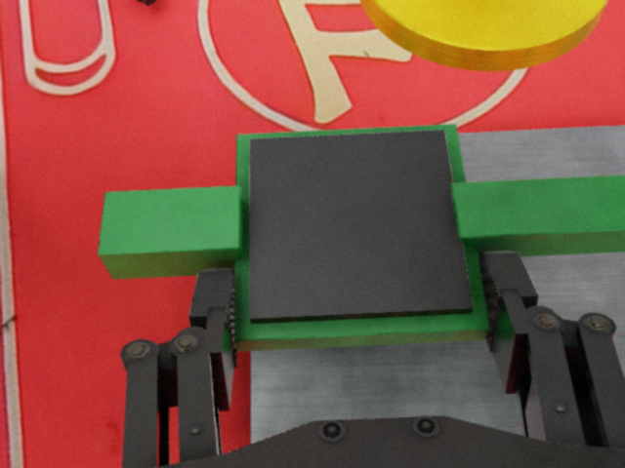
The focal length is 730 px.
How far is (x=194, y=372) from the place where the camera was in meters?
0.15

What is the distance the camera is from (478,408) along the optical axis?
21.3 centimetres

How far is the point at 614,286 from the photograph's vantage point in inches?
9.10

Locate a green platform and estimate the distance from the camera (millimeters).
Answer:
(302, 220), 181 millimeters

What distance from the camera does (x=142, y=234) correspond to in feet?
0.58

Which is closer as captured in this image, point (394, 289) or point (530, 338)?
point (530, 338)

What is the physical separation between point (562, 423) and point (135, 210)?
10.9 cm

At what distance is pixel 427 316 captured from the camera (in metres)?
0.17

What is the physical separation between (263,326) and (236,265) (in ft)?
0.06

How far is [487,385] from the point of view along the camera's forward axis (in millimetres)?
217

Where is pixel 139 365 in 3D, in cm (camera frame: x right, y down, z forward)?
(-3.5, 2.7, 14.8)

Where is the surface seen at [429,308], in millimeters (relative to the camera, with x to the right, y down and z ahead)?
(27, 17, 169)

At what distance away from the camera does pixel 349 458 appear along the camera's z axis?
123mm

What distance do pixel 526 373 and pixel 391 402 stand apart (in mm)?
66

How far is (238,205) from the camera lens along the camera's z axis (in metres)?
0.18

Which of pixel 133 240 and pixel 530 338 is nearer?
pixel 530 338

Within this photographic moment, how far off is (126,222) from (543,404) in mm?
104

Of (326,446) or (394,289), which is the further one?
(394,289)
